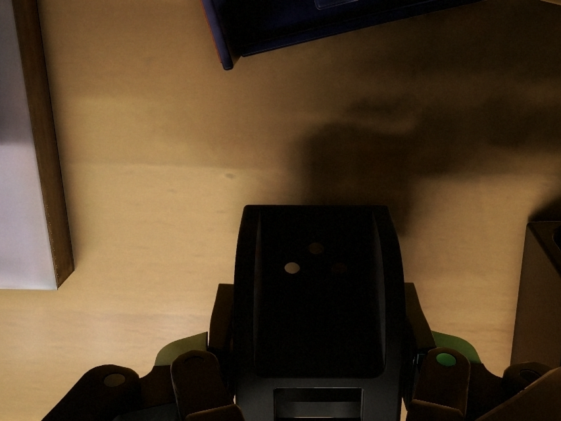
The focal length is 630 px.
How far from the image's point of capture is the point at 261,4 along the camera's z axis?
0.183 meters

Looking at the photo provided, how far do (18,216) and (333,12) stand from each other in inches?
4.66

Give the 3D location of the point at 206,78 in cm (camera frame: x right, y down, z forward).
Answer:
(-2.3, -4.2, 19.9)

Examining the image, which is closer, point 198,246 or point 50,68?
point 50,68

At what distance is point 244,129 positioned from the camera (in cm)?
20.5

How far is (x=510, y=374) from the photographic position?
0.479 feet

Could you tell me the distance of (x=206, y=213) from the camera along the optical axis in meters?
0.218

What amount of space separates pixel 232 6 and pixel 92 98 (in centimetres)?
5.6

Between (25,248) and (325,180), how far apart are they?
102 mm

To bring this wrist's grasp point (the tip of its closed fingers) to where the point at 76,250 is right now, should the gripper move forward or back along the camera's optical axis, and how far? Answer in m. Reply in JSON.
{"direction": "forward", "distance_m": 0.026}

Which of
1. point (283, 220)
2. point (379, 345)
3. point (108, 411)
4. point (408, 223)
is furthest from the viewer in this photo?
point (408, 223)

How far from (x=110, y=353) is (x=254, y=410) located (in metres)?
0.095

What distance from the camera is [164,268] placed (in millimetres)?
228

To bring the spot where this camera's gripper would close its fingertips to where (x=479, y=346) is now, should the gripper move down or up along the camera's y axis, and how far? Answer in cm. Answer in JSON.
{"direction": "down", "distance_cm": 2.1}

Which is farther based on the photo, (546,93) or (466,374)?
(546,93)

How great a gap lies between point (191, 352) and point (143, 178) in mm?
77

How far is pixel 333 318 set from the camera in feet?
0.626

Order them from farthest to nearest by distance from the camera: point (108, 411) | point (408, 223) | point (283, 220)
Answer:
point (408, 223)
point (283, 220)
point (108, 411)

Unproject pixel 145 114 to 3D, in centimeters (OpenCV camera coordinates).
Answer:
(-4.4, -3.1, 20.5)

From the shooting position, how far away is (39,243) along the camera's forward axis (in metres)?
0.209

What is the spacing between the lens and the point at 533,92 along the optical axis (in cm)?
19.6

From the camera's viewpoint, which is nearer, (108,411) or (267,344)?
(108,411)

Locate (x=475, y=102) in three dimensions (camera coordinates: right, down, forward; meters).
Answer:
(0.062, -0.034, 0.198)

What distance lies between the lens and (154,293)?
23.3 centimetres

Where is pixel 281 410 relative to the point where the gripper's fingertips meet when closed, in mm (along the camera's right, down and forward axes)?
(-11, 39, 19)

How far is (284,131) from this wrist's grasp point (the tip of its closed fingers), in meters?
0.058

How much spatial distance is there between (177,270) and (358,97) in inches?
3.51
